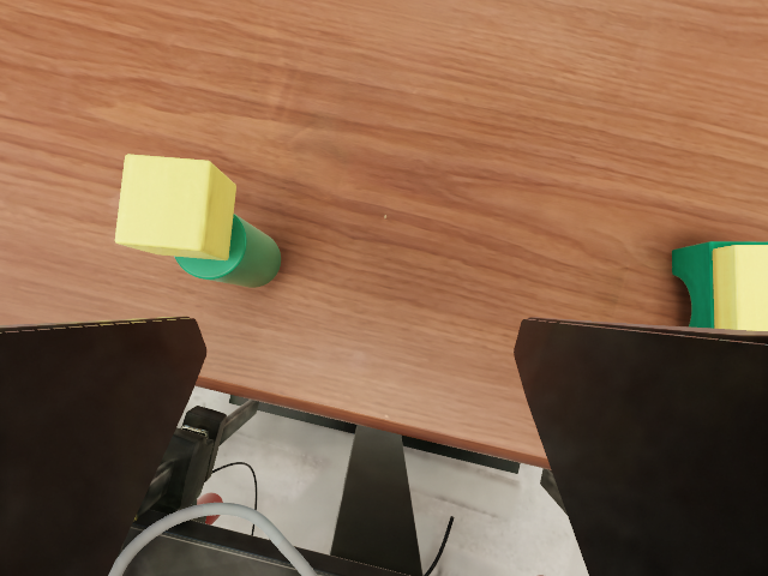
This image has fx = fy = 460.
- Within 40 mm, is the end effector aimed at the yellow cube @ <160, 217>?
- no
- Where does the green cylinder @ <245, 257> sit laterally compared with the fingertips?
- left by 49 mm
- Estimate the straight-line distance from the gripper tips to the point at <262, 364>.
- ~145 mm
- How far is the point at <477, 287> from my fingertips?
- ~142 mm
- Do I correct left or right to get aligned with the point at <267, 63>?
- left
- How far past the fingertips, in the pointing direction, is the green cylinder @ <245, 257>?
- ~72 mm
